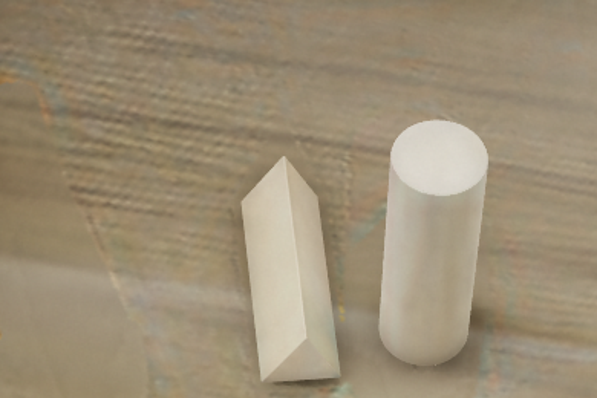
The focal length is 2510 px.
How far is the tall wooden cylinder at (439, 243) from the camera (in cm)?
78.3
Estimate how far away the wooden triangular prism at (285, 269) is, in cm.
80.4
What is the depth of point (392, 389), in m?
0.810
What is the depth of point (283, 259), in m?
0.814
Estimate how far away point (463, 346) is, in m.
0.820
